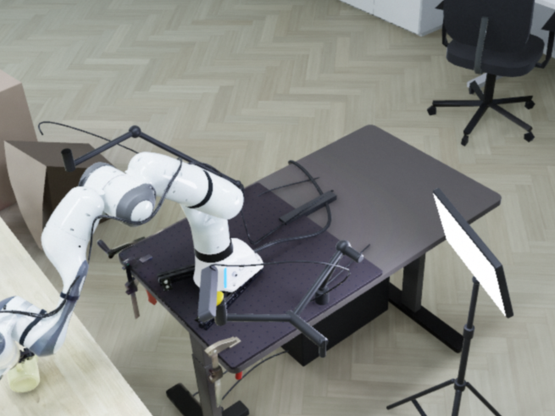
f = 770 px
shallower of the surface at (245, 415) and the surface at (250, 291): the surface at (250, 291)
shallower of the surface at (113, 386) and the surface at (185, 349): the surface at (113, 386)
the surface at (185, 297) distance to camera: 2.42 m
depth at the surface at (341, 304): 2.40 m
